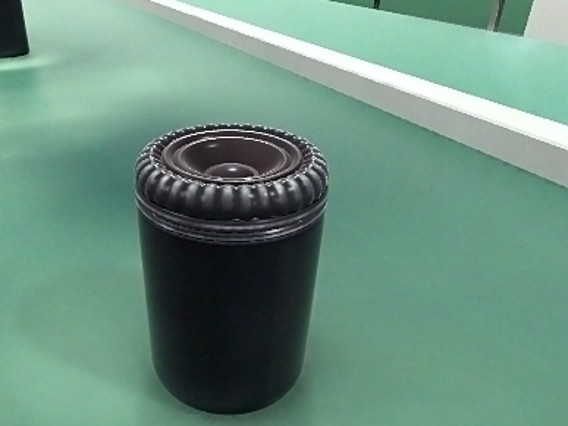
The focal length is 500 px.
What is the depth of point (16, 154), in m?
0.382
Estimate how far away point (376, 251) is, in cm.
27.0
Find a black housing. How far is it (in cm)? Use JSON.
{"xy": [198, 231], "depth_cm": 13.7}
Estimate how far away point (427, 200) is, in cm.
32.4
